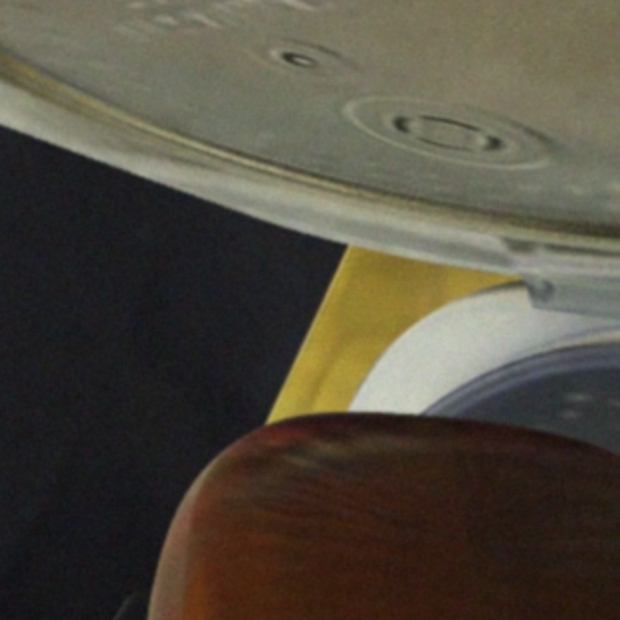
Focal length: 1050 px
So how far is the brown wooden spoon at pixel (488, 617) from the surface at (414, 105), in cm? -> 16.4 cm.
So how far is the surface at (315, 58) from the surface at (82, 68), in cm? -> 7.4 cm.
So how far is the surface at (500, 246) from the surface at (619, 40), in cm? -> 15.2 cm.
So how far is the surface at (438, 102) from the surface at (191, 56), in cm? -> 5.0 cm.
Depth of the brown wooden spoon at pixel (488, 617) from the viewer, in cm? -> 4.7 cm.
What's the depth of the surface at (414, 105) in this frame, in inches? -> 8.0 in.
